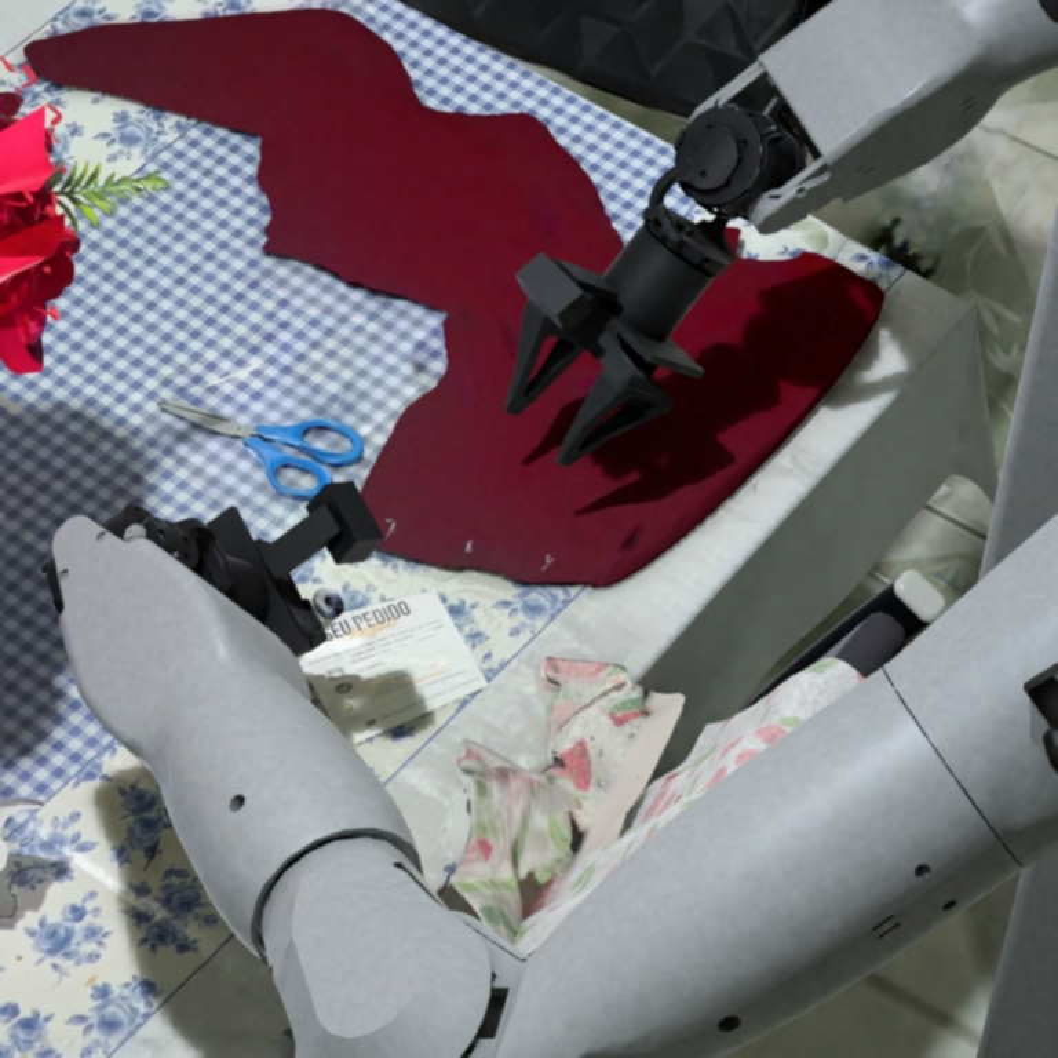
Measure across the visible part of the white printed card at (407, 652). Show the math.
Real size ≈ 10.2 cm
Edge pixels: (317, 693), (457, 631)
Apparent size = √((457 − 317)² + (693 − 631)²) = 153 px
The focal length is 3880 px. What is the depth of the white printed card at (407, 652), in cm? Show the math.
Depth = focal length × real size ÷ apparent size = 3880 × 10.2 ÷ 153 = 258.7 cm
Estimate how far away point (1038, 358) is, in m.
1.923
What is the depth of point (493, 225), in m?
2.703
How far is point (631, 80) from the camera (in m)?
2.967
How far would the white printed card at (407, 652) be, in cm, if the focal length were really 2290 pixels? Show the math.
Depth = focal length × real size ÷ apparent size = 2290 × 10.2 ÷ 153 = 152.7 cm
